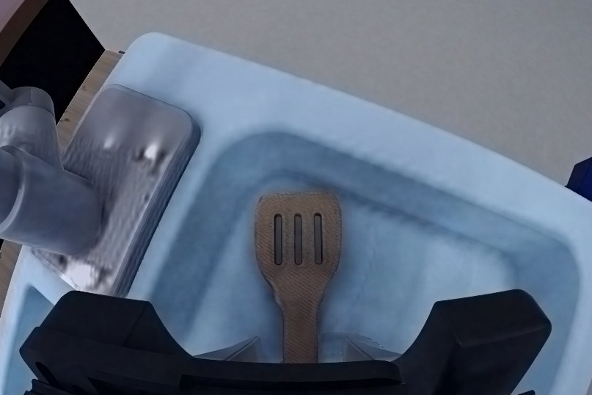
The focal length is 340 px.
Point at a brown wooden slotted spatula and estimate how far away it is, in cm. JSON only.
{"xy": [307, 288], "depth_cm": 15.6}
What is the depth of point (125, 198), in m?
0.109
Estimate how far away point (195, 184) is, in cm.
12.2
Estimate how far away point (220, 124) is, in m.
0.127
